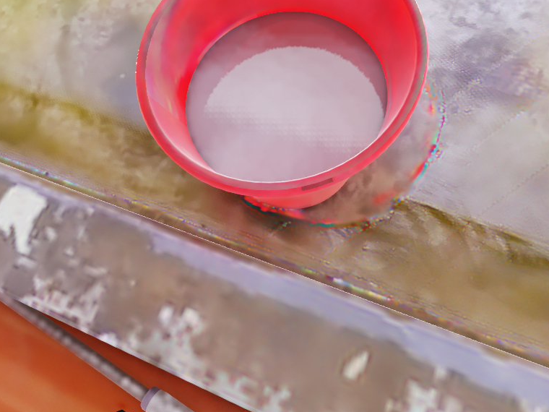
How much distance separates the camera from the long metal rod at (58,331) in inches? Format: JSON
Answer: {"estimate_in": 21.9}
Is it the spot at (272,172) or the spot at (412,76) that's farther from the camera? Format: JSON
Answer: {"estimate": "spot at (272,172)"}
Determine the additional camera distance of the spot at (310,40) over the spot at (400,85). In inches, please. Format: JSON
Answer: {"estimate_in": 3.2}
